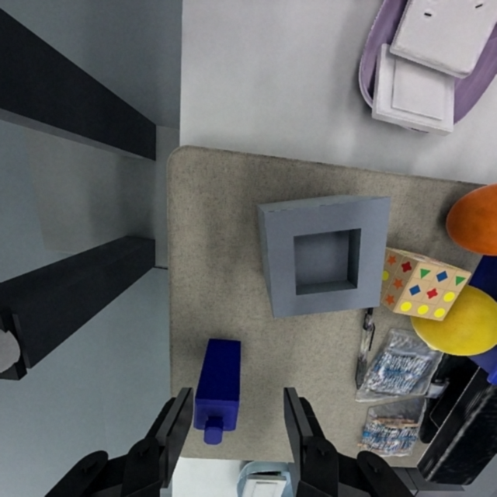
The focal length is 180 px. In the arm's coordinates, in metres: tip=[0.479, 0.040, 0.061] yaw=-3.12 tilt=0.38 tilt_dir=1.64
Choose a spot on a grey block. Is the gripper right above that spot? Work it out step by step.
Grey block: at (338, 265)
Going straight down, the gripper lands at: (241, 299)
Offset right in the image: about 0.086 m
Offset up in the image: about 0.071 m
Image right, in the arm's axes = (cos(yaw), sin(yaw)) = (cos(-3.12), sin(-3.12)) = (-1.000, -0.022)
Image up, in the arm's axes = (-sin(yaw), cos(yaw)) = (0.022, -1.000)
Move = offset right * image right + offset up * image up = 0.086 * (-1.000, -0.022) + 0.071 * (0.022, -1.000) = (-0.084, -0.073) m
Goal = tip + move = (0.479, 0.040) + (-0.084, -0.073) = (0.395, -0.033) m
Length of the move = sqrt((-0.084)^2 + (-0.073)^2) = 0.111 m
Lined up (within 0.02 m)? 0.111 >= 0.02, so no
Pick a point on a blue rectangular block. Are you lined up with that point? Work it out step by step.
Blue rectangular block: at (226, 368)
Going straight down, the gripper lands at: (241, 299)
Offset right in the image: about -0.017 m
Offset up in the image: about -0.064 m
Image right, in the arm's axes = (cos(yaw), sin(yaw)) = (cos(-3.12), sin(-3.12)) = (-1.000, -0.022)
Image up, in the arm's axes = (-sin(yaw), cos(yaw)) = (0.022, -1.000)
Move = offset right * image right + offset up * image up = -0.017 * (-1.000, -0.022) + (-0.064) * (0.022, -1.000) = (0.016, 0.064) m
Goal = tip + move = (0.479, 0.040) + (0.016, 0.064) = (0.495, 0.104) m
Length of the move = sqrt(0.016^2 + 0.064^2) = 0.066 m
Lined up (within 0.02 m)? 0.066 >= 0.02, so no
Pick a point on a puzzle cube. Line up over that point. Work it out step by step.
Puzzle cube: at (413, 294)
Going straight down, the gripper lands at: (241, 299)
Offset right in the image: about 0.166 m
Offset up in the image: about 0.037 m
Image right, in the arm's axes = (cos(yaw), sin(yaw)) = (cos(-3.12), sin(-3.12)) = (-1.000, -0.022)
Image up, in the arm's axes = (-sin(yaw), cos(yaw)) = (0.022, -1.000)
Move = offset right * image right + offset up * image up = 0.166 * (-1.000, -0.022) + 0.037 * (0.022, -1.000) = (-0.165, -0.041) m
Goal = tip + move = (0.479, 0.040) + (-0.165, -0.041) = (0.314, -0.001) m
Length of the move = sqrt((-0.165)^2 + (-0.041)^2) = 0.170 m
Lined up to begin with (within 0.02 m)? 0.170 >= 0.02, so no
